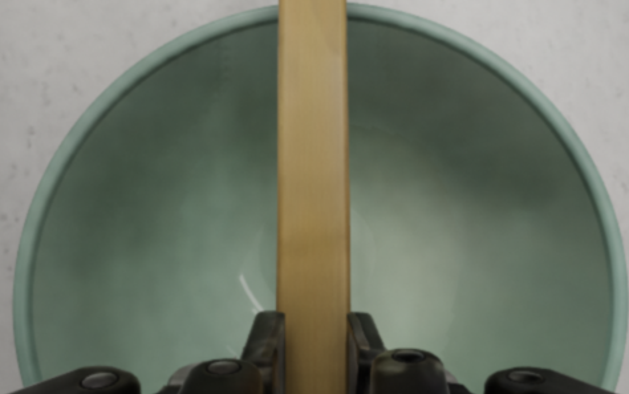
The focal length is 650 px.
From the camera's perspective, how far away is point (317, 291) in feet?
0.471

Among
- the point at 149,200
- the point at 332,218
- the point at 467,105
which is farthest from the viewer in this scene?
the point at 149,200

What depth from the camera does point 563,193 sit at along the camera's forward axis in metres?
0.187

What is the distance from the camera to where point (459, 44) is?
16.8cm

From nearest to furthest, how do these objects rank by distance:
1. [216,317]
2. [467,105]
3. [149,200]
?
[467,105], [149,200], [216,317]

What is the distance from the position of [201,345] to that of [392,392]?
162mm

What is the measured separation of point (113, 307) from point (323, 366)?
0.317 feet

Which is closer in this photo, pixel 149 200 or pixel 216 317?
pixel 149 200

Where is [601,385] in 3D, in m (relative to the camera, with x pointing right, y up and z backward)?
(0.079, -0.052, -0.180)

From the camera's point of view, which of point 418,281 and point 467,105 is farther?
point 418,281

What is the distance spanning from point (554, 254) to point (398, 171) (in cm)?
6.7

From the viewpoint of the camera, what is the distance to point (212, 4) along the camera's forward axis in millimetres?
252

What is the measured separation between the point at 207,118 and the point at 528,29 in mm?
134

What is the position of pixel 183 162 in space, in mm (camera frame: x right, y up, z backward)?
(-46, 12, -226)

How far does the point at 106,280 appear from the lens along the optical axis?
211 millimetres

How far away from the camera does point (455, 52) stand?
171 millimetres

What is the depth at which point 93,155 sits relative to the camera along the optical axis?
18.0 centimetres

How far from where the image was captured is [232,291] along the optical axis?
0.831ft

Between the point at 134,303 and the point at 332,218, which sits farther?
the point at 134,303

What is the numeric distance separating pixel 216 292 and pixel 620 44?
0.618 ft

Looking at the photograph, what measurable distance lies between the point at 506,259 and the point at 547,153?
0.053 metres

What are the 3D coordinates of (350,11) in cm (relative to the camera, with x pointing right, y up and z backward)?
(1.0, 4.8, -16.6)

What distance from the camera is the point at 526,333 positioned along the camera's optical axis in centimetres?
21.4
